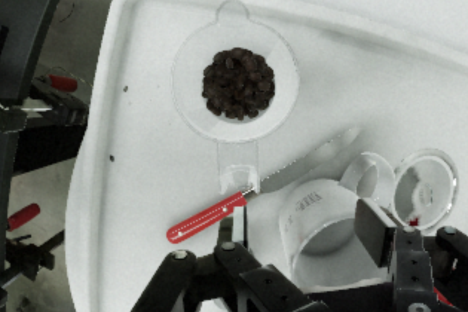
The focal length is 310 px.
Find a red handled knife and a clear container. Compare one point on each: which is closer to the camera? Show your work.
Red handled knife: at (272, 182), depth ≈ 27.9 cm
Clear container: at (231, 165), depth ≈ 20.4 cm
Compare the depths: 20.4 < 27.9
Closer to the camera: clear container
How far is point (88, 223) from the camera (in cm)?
26.7
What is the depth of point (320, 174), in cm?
28.3
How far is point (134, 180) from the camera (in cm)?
28.6
